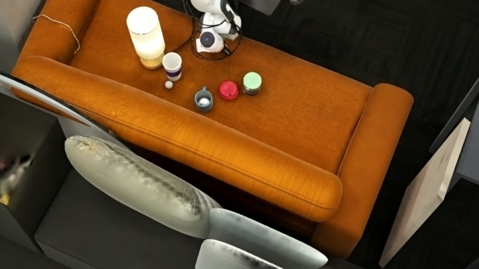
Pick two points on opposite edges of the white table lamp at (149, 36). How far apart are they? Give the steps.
True size ≈ 13.9 cm
Edge pixels: (133, 42), (162, 32)
Size in pixels = √((162 − 133)² + (42 − 32)²) = 31 px
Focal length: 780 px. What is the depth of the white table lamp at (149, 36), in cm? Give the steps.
Depth = focal length × true size / size in pixels = 780 × 13.9 / 31 = 349.7 cm
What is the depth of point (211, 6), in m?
3.325
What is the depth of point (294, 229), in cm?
374.0
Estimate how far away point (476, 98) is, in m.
4.237
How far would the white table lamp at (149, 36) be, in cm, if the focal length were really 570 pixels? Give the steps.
Depth = focal length × true size / size in pixels = 570 × 13.9 / 31 = 255.6 cm
